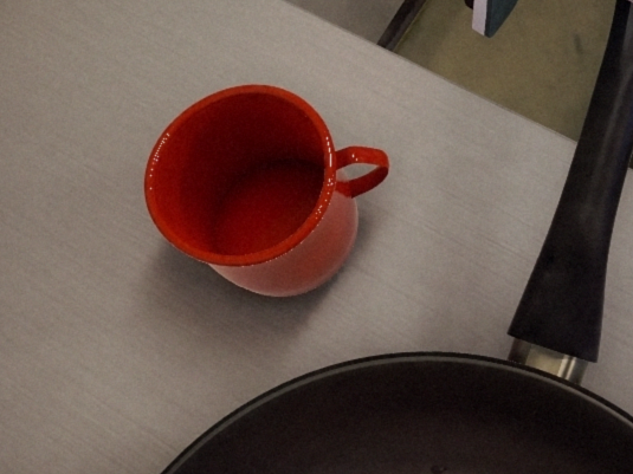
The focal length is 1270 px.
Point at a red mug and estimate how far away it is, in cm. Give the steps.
Location: (285, 195)
Opposite edges: (165, 129), (354, 242)
Span in the image = sqrt((354 - 165)^2 + (242 - 129)^2) = 220 px
Real span: about 10.9 cm
Depth = focal length * real span / span in the image = 1270 * 10.9 / 220 = 62.9 cm
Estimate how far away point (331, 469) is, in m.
0.603
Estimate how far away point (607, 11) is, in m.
1.657
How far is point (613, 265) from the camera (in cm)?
62.3
